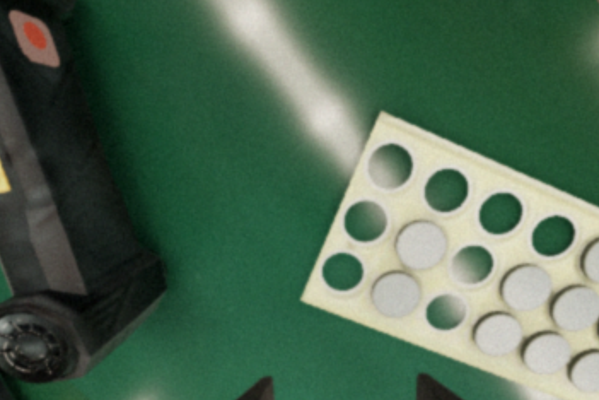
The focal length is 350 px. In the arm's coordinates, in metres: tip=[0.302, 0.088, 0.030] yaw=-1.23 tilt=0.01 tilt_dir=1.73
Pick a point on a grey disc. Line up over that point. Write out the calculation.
Grey disc: pixel (396, 296)
Spot straight below the gripper: (341, 279)
Gap right in the picture ~ 0.030 m
Gap up in the picture ~ -0.008 m
Picture right, in the arm's axes = (cos(yaw), sin(yaw)) = (cos(-1.23), sin(-1.23)) = (0.334, -0.942)
Picture up, in the arm's axes = (-sin(yaw), cos(yaw)) = (0.942, 0.334)
Move = gap right * picture right + gap up * picture up = 0.030 * (0.334, -0.942) + (-0.008) * (0.942, 0.334) = (0.002, -0.031) m
Target = tip + move = (0.302, 0.088) + (0.002, -0.031) = (0.304, 0.057) m
Length of the move = sqrt(0.002**2 + (-0.031)**2) = 0.031 m
Lined up before the move (within 0.02 m)? 0.031 >= 0.02, so no
